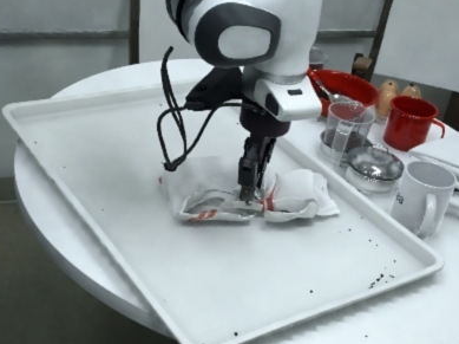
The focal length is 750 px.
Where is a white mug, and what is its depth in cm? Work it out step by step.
Pixel: (411, 201)
Endpoints: (397, 188), (446, 208)
Size in the image = √((446 − 397)² + (208 − 188)²) = 53 px
Physical size ≈ 7.9 cm
Depth = focal length × physical size / size in the image = 750 × 7.9 / 53 = 111.8 cm
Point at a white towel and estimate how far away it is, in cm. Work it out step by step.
Pixel: (290, 201)
Endpoints: (159, 187), (326, 190)
Size in the image = √((326 − 159)² + (190 − 187)²) = 167 px
Physical size ≈ 28.2 cm
Depth = focal length × physical size / size in the image = 750 × 28.2 / 167 = 126.6 cm
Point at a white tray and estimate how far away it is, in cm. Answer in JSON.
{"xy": [179, 271], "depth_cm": 102.3}
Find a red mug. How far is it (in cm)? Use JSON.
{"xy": [401, 134], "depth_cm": 139.6}
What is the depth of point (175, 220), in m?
1.120
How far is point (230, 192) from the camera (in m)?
1.141
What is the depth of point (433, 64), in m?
2.341
